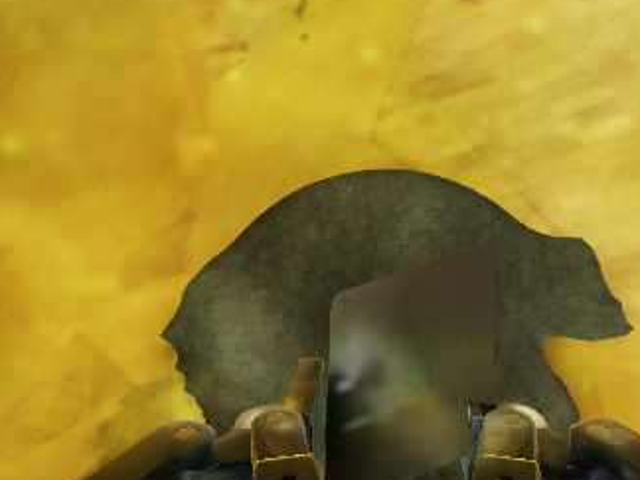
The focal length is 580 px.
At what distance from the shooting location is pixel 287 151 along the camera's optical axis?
0.729 feet

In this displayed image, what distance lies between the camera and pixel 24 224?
17.9 centimetres

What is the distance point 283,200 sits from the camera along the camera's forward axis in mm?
233

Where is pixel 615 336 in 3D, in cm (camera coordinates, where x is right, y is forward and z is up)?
(11.9, 21.7, -3.9)

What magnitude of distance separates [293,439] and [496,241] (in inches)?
5.56

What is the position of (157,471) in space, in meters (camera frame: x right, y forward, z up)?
(-0.031, 0.111, -0.045)

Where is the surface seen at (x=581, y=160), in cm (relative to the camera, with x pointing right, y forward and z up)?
(9.5, 20.4, 2.8)

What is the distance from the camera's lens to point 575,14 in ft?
0.546

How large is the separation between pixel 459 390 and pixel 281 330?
0.105 metres

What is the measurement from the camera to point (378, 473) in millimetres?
140

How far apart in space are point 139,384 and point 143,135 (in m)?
0.093

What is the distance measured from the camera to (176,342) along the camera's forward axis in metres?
0.229

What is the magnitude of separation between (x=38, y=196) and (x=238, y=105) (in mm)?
68

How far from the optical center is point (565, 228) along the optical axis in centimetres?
22.0

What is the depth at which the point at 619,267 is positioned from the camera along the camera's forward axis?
0.212 metres

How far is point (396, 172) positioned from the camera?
9.11 inches

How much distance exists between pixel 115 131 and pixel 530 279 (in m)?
0.161
